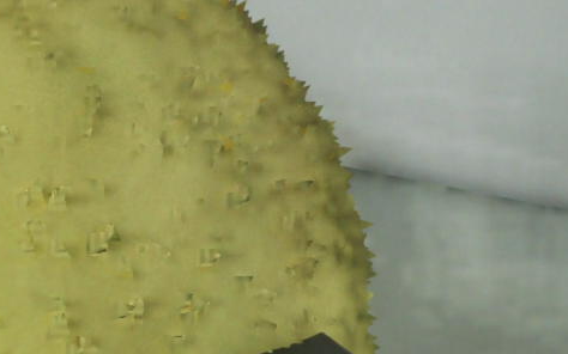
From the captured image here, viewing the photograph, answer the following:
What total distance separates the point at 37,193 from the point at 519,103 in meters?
0.19

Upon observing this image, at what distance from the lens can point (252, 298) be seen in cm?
8.2

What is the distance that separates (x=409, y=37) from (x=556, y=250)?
2.85 inches

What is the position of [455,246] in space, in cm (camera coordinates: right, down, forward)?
(4.8, 2.0, 23.1)

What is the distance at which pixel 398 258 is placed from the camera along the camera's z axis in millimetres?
226

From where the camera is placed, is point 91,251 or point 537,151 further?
point 537,151

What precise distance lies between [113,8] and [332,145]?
51 mm

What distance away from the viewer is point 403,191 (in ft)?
0.83

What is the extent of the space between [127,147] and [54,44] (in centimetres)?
1.3

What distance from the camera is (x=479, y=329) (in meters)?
0.20

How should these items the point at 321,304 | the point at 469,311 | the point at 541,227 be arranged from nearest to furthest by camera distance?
1. the point at 321,304
2. the point at 469,311
3. the point at 541,227

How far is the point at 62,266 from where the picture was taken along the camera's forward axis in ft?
0.22

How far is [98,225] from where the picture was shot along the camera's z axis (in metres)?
0.07

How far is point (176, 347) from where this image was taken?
0.233ft

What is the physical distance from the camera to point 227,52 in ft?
0.37

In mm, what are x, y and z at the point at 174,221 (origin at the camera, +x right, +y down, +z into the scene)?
(-10, 4, 78)

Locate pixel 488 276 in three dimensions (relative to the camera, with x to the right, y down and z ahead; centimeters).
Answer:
(5.4, 2.7, 22.0)

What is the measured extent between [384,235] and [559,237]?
4.9 cm

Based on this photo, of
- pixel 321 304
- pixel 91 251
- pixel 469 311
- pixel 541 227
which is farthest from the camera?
pixel 541 227

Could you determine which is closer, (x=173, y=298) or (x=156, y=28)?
(x=173, y=298)

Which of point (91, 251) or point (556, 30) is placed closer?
point (91, 251)

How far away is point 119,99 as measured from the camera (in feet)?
0.27

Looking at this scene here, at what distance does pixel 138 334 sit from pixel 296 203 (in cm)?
3.5
